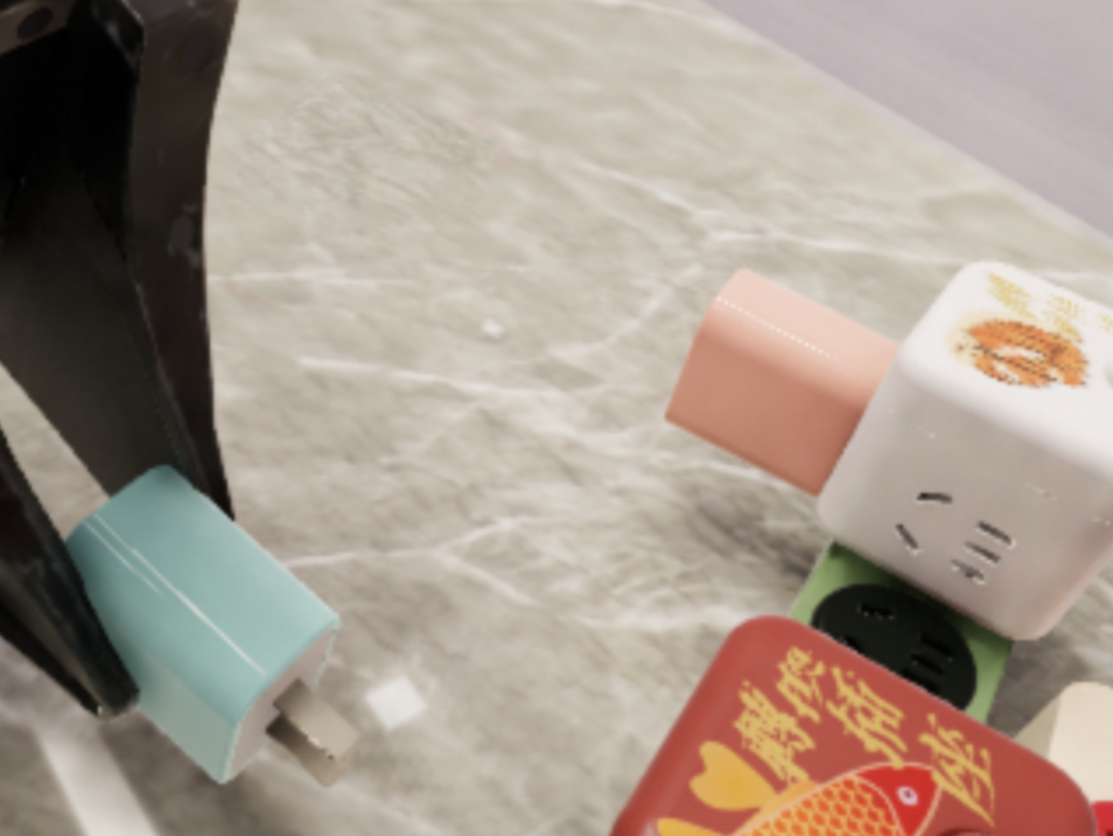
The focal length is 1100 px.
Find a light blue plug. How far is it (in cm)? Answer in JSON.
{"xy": [215, 645], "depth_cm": 17.8}
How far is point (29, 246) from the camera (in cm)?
19.0
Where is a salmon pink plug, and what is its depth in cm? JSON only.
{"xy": [729, 393], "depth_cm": 26.9}
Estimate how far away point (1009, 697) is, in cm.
28.1
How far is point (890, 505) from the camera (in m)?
0.249
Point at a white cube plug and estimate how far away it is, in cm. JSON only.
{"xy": [1030, 369], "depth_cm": 23.0}
